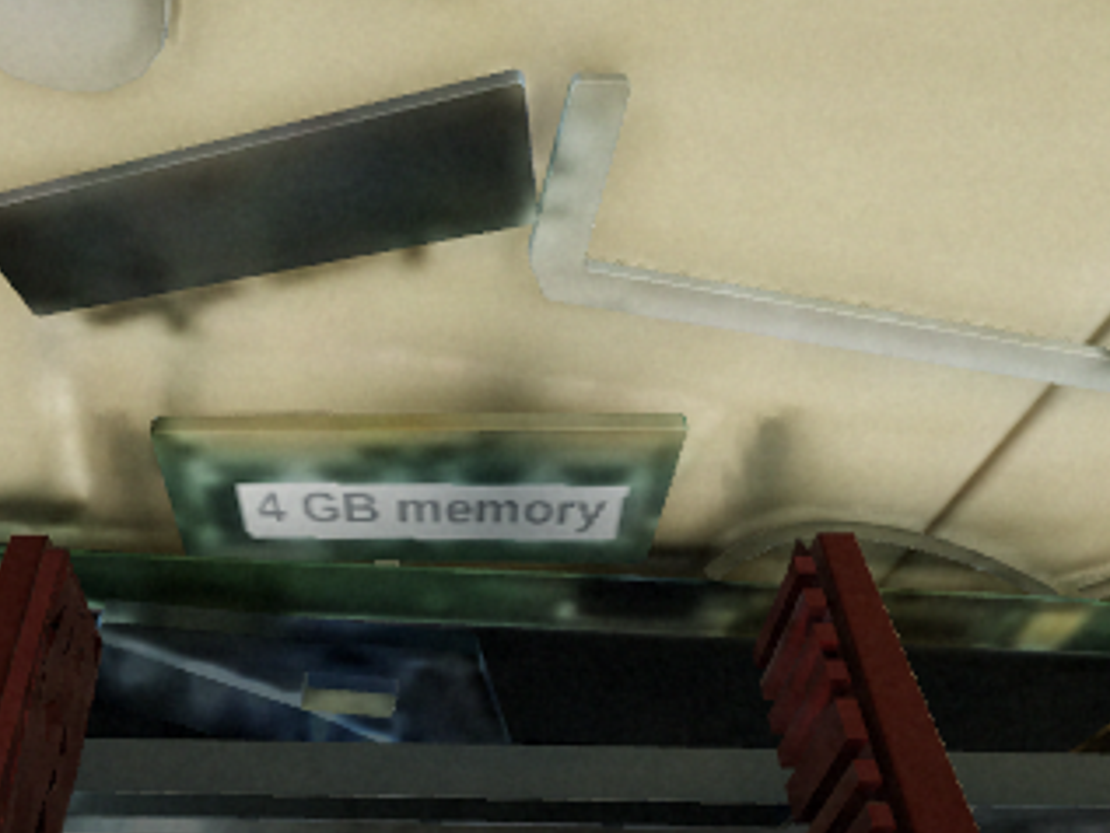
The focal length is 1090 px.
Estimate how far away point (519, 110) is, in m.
0.104
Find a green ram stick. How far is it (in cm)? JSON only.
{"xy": [397, 470], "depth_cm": 14.3}
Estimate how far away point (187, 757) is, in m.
0.142
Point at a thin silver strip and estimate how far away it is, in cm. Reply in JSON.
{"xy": [751, 309], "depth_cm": 12.4}
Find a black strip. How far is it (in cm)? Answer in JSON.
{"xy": [239, 215], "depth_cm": 11.3}
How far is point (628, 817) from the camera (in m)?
0.154
